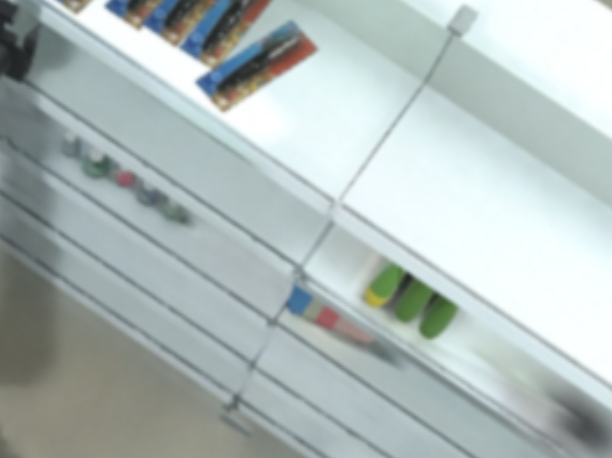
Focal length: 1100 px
**Work out how far the spot at x=445, y=73 is from the spot at x=527, y=129. I need it in metres. Answer in JSON.**
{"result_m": 0.17}

**Could you estimate how far the spot at x=468, y=289 is from the camera? I need it in metres. Answer in JSON.**
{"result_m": 1.79}

**Determine whether the spot at x=145, y=396 is located at a distance greater than 7 meters from the camera. Answer in JSON.**
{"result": false}

**Compute the depth of the spot at x=396, y=340 in camera coordinates. I need it in metres. Answer in JSON.**
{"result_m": 2.05}

